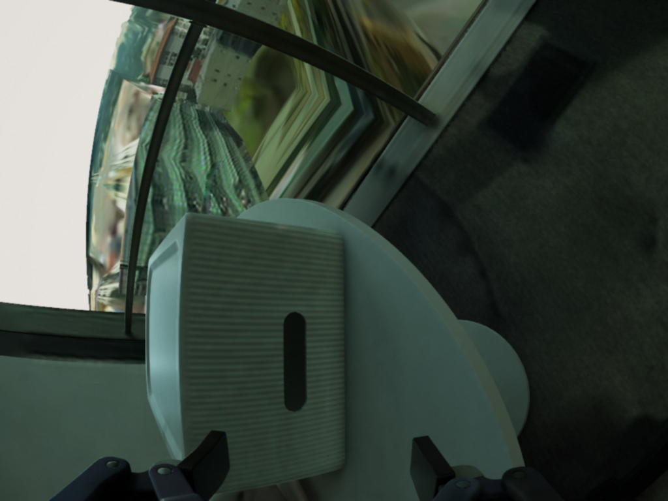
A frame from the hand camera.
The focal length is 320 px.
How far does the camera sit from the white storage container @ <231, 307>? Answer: approximately 26.3 cm
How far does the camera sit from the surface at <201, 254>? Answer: approximately 25.5 cm
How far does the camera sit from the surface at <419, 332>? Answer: approximately 25.4 cm
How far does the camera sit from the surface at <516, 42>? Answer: approximately 84.4 cm
